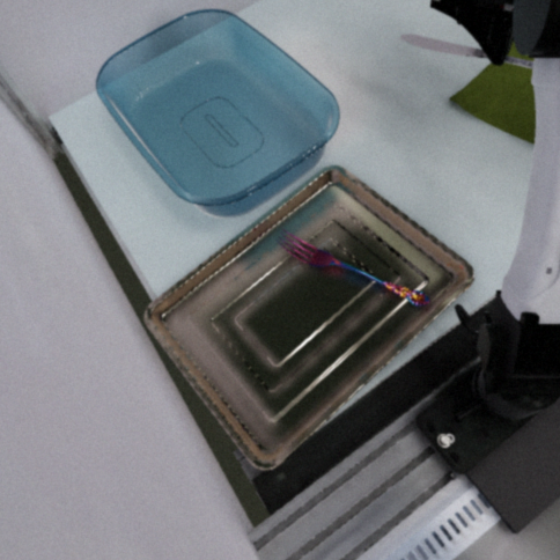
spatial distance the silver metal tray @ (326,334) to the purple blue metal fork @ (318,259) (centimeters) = 10.4
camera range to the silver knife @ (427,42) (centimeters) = 61.3
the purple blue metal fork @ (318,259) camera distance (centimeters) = 59.9
